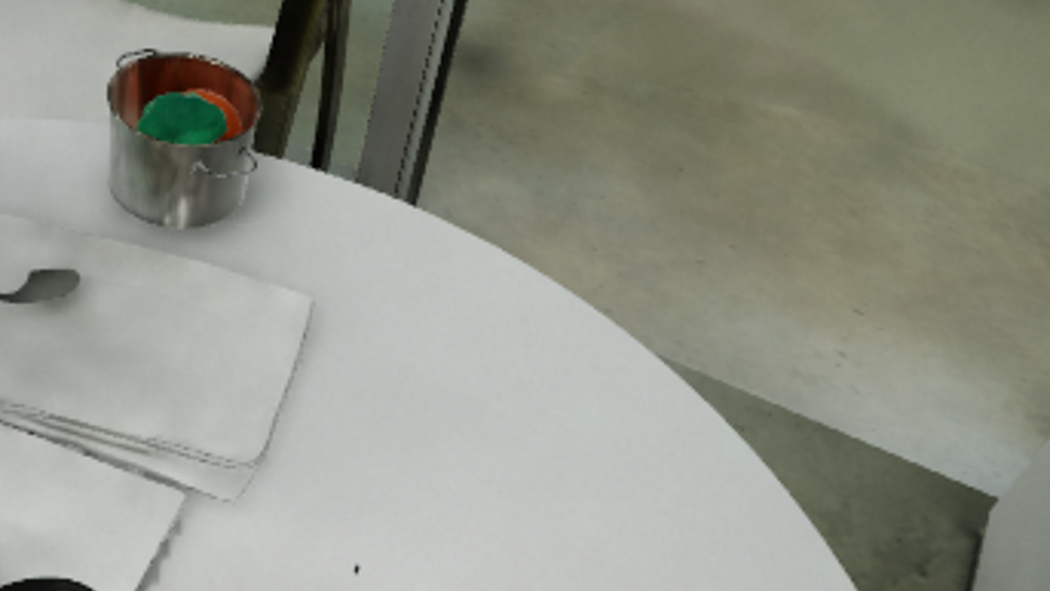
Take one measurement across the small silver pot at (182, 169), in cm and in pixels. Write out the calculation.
Real size ≈ 11.4 cm
Opposite edges: (171, 229), (189, 52)
Size in pixels = √((189 − 171)² + (229 − 52)²) = 178 px
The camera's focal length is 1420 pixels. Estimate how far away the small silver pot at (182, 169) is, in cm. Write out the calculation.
Depth = focal length × real size ÷ size in pixels = 1420 × 11.4 ÷ 178 = 90.9 cm
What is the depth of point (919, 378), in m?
1.974
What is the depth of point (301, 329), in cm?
82.7
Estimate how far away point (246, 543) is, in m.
0.728
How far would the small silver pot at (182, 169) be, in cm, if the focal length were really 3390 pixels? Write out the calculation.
Depth = focal length × real size ÷ size in pixels = 3390 × 11.4 ÷ 178 = 217.1 cm
